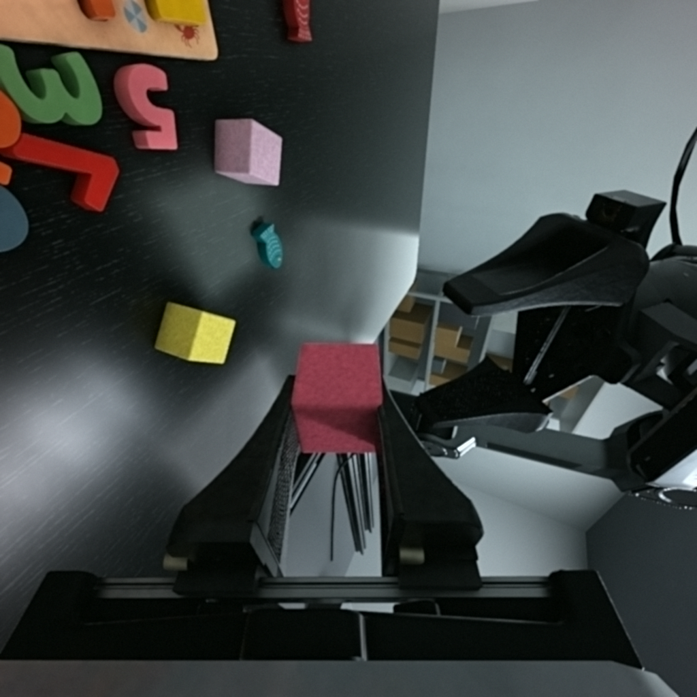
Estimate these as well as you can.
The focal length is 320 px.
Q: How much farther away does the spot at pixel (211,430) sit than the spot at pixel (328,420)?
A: The gap is 7.0 inches.
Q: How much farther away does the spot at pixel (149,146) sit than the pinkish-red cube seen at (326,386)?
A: The gap is 2.2 inches.
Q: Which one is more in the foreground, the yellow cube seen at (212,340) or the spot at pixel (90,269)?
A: The spot at pixel (90,269) is nearer.
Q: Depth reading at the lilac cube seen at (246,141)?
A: Looks like 8.7 inches.
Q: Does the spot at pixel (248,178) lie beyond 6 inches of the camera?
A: yes
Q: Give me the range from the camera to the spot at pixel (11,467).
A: I'd estimate 6.7 inches.
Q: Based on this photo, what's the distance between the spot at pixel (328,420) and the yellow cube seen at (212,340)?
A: roughly 5.6 inches
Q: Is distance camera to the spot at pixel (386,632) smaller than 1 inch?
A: no
